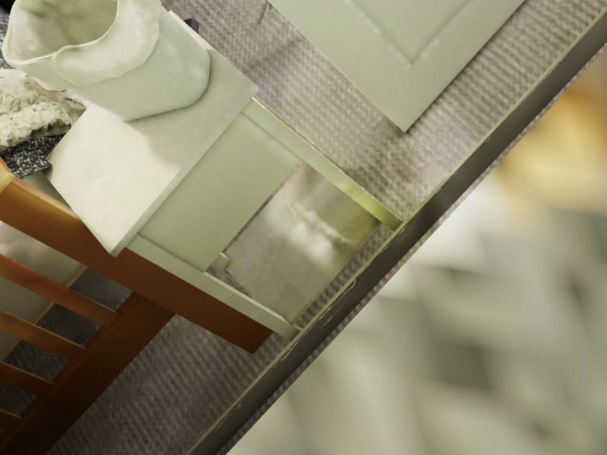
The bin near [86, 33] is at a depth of 2.3 m.
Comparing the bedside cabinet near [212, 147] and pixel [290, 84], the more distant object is pixel [290, 84].
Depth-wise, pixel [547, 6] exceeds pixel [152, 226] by 0.5 m.
